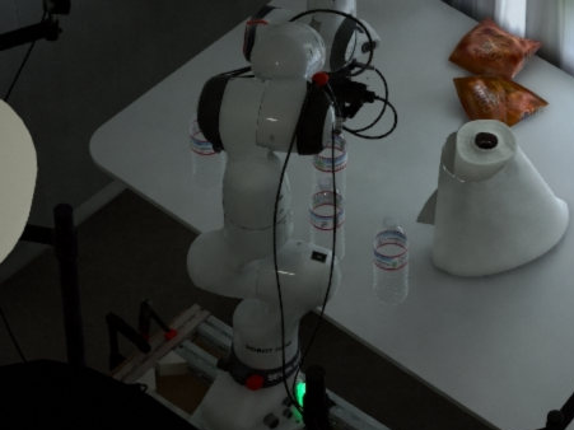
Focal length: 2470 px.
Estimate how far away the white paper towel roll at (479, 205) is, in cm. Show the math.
True size ≈ 24.1 cm
Endpoints: (432, 241), (533, 166)
Apparent size = sqrt((533 - 432)^2 + (241 - 166)^2) = 126 px
Depth = focal length * true size / apparent size = 2470 * 24.1 / 126 = 472.4 cm
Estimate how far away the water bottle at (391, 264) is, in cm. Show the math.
True size ≈ 6.3 cm
Endpoints: (373, 264), (408, 264)
Apparent size = 408 - 373 = 35 px
Depth = focal length * true size / apparent size = 2470 * 6.3 / 35 = 444.6 cm
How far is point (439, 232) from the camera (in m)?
4.49
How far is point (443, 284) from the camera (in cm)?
453.5
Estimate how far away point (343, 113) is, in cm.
446.8
